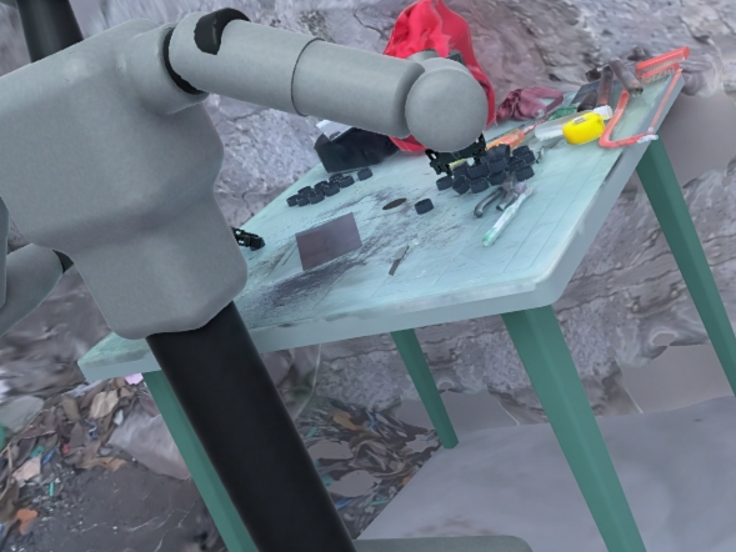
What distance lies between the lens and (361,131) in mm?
2180

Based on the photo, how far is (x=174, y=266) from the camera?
137.6cm

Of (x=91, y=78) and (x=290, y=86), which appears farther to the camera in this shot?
(x=91, y=78)

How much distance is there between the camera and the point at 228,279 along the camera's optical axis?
4.725ft

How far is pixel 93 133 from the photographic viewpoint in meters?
1.28

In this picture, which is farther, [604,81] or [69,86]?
[604,81]

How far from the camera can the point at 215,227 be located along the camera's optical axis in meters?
1.44

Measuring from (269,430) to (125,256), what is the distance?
1.032 feet

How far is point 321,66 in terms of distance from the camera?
116.8 centimetres

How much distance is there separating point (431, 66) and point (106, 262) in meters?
0.51

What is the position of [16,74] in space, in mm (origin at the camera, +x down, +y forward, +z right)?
(-245, 1322, -426)

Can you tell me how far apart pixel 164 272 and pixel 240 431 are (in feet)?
0.84

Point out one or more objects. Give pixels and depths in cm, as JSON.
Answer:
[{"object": "red hacksaw", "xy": [671, 64], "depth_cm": 191.5}, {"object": "sandpaper sheet", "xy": [344, 241], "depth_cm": 179.2}, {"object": "maroon rag", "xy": [514, 110], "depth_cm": 204.6}]

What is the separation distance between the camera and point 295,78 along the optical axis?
46.48 inches

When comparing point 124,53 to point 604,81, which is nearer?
point 124,53

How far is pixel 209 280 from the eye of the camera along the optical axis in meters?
1.41

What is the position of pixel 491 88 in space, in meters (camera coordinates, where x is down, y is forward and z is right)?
(-0.362, 2.095, 0.238)

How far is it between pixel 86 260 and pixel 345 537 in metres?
0.55
